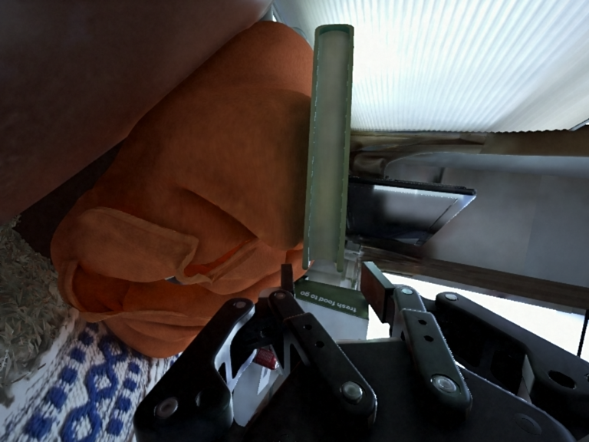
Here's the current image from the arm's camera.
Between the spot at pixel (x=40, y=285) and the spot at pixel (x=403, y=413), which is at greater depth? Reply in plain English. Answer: In terms of distance to the camera, between the spot at pixel (x=40, y=285) and the spot at pixel (x=403, y=413) the larger belongs to the spot at pixel (x=40, y=285).
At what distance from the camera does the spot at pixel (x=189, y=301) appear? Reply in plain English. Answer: Along the camera's viewing axis, the spot at pixel (x=189, y=301) is 26.3 centimetres out.
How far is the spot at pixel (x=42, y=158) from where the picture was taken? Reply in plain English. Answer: In camera coordinates, the spot at pixel (x=42, y=158) has a depth of 13.3 centimetres.
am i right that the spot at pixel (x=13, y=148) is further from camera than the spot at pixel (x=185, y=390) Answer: yes
